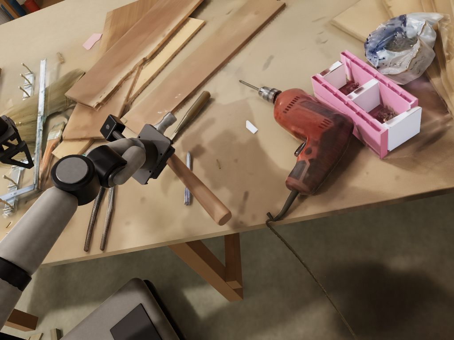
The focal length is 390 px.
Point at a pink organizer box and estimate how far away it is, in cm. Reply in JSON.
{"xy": [386, 134], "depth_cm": 70.3}
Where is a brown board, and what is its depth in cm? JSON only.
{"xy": [89, 119], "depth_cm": 109.9}
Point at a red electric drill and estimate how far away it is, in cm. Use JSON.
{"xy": [325, 130], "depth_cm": 74.9}
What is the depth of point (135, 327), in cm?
143.6
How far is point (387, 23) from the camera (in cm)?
84.2
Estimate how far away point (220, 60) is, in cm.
106.1
